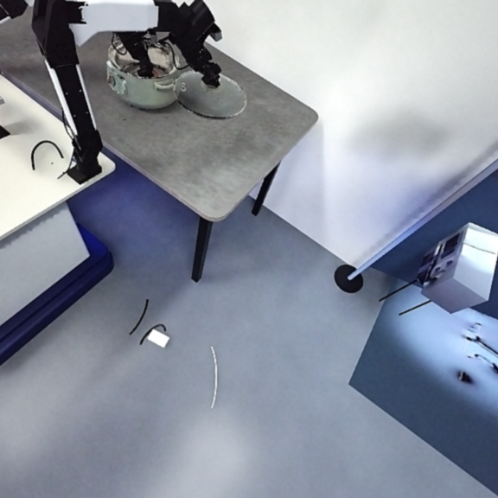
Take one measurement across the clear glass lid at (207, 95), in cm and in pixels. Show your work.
Real size ≈ 23.2 cm
Opposite edges: (173, 91), (246, 100)
Size in the image = √((246 - 173)² + (100 - 91)²) = 74 px
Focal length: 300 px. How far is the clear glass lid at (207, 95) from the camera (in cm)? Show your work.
Depth = focal length × real size / size in the image = 300 × 23.2 / 74 = 94.1 cm
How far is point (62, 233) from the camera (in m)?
1.173
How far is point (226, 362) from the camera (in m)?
1.484
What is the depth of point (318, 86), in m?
1.265
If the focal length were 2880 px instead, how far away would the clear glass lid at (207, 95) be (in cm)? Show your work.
Depth = focal length × real size / size in the image = 2880 × 23.2 / 74 = 902.9 cm
